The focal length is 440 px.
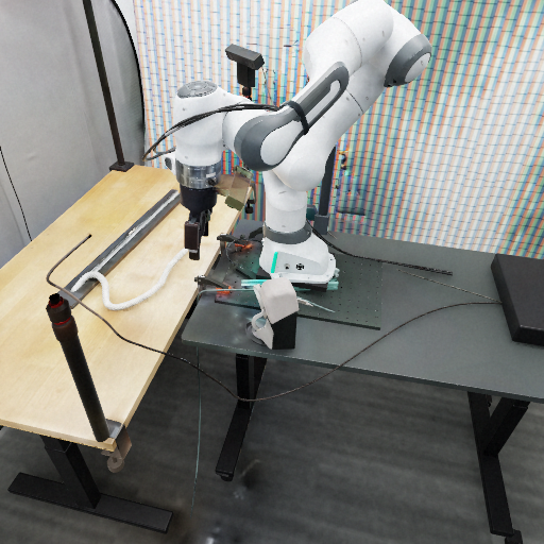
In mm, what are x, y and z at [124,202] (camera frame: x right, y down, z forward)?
(-552, -261, 1643)

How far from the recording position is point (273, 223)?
116.7 cm

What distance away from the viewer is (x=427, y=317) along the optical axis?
3.943 feet

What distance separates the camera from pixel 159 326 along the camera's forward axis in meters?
1.159

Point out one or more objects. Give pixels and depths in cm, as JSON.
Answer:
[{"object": "headset", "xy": [276, 313], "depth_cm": 99.8}, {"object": "black channel bar", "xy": [138, 235], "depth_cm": 145.3}, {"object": "white flexible rope", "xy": [87, 276], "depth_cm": 126.0}]

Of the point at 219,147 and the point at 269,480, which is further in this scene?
the point at 269,480

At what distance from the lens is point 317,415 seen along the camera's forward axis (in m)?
1.797

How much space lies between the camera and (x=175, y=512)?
149.2cm

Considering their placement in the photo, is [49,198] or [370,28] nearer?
[370,28]

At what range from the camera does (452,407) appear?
1.849 m

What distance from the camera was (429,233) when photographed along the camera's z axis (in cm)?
206.6

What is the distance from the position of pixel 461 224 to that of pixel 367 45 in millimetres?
1386

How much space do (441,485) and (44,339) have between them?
4.665 ft

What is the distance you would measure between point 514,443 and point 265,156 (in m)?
1.627

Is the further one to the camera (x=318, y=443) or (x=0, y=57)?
(x=318, y=443)

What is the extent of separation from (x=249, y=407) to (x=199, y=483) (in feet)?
1.056

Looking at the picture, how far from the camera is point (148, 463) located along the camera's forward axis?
5.316ft

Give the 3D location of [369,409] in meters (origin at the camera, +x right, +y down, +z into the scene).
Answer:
(0.406, 0.574, 1.829)
